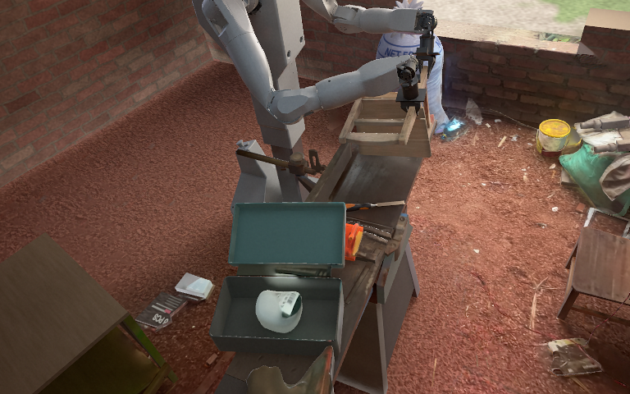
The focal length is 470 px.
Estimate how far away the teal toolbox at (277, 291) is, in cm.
162.5
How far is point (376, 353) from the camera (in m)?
1.971
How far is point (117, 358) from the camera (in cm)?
221.3
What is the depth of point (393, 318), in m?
2.093
